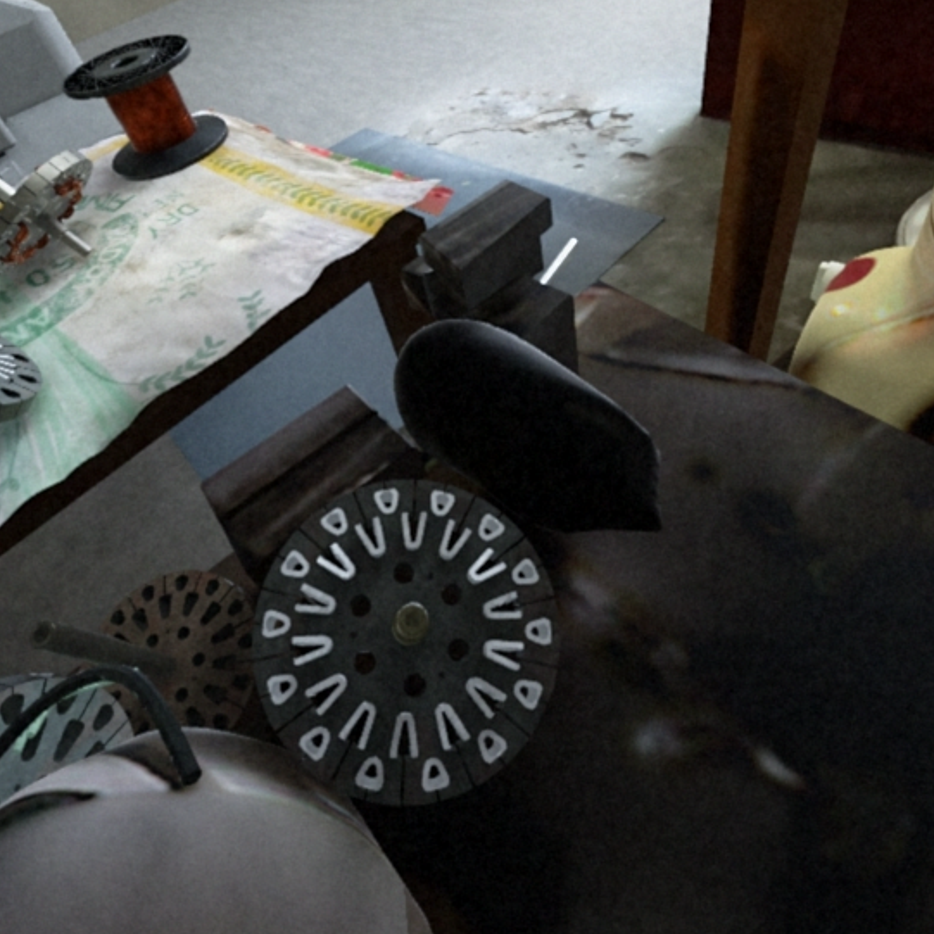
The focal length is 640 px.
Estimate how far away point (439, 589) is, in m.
0.266
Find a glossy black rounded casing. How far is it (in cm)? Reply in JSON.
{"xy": [601, 475], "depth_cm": 30.6}
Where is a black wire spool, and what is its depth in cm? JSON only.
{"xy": [152, 113], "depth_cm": 59.2}
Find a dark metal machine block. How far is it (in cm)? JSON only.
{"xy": [460, 273], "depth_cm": 34.0}
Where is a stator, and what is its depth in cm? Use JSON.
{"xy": [396, 631], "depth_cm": 23.7}
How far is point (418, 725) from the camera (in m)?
0.246
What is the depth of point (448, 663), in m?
0.255
